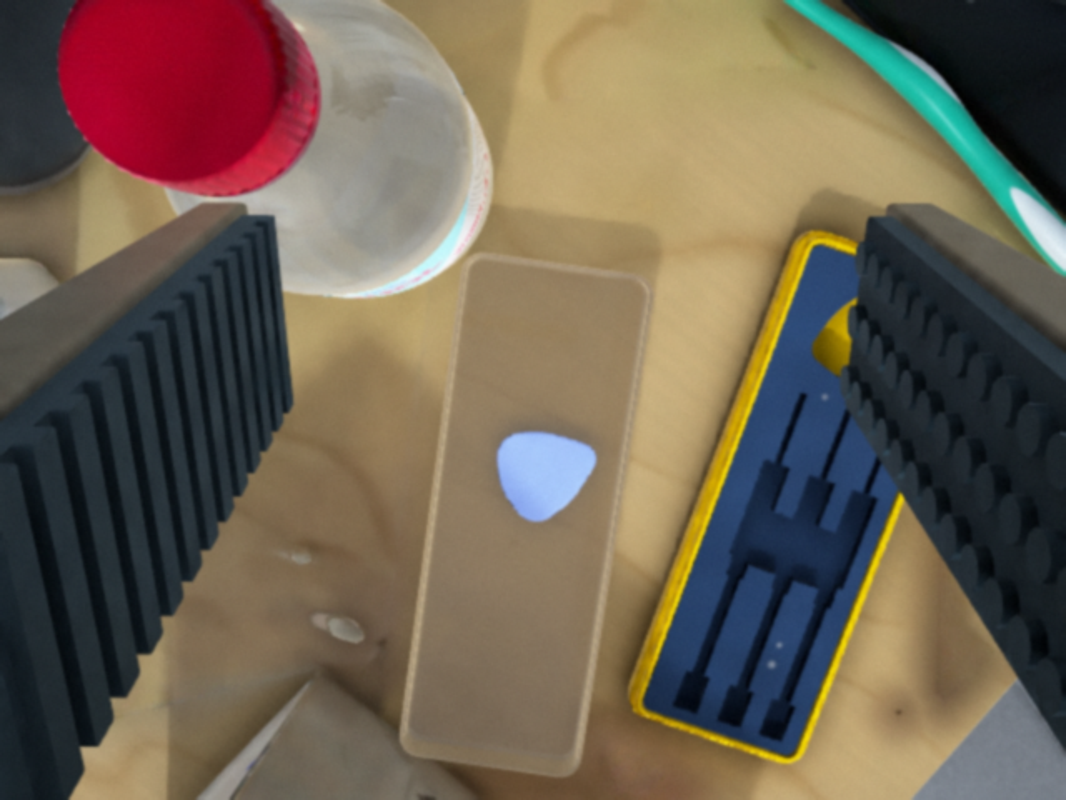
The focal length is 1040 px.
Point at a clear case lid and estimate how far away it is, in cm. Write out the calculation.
Position in the image: (497, 630)
Endpoints: (487, 766), (560, 263)
Apparent size = √((560 - 487)² + (766 - 263)²) = 508 px
Physical size ≈ 17.2 cm
Depth = focal length × physical size / apparent size = 1040 × 17.2 / 508 = 35.2 cm
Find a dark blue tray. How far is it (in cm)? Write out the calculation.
Position in the image: (816, 530)
Endpoints: (726, 473), (880, 531)
Apparent size = √((880 - 726)² + (531 - 473)²) = 165 px
Physical size ≈ 5.3 cm
Depth = focal length × physical size / apparent size = 1040 × 5.3 / 165 = 33.4 cm
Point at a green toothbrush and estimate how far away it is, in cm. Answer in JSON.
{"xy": [956, 125], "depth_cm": 31.6}
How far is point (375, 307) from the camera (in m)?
0.341
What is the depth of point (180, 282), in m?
0.076
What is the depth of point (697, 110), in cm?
33.0
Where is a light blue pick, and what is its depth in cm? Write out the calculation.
Position in the image: (558, 469)
Endpoints: (499, 476), (587, 476)
Apparent size = 587 - 499 = 88 px
Physical size ≈ 2.9 cm
Depth = focal length × physical size / apparent size = 1040 × 2.9 / 88 = 34.3 cm
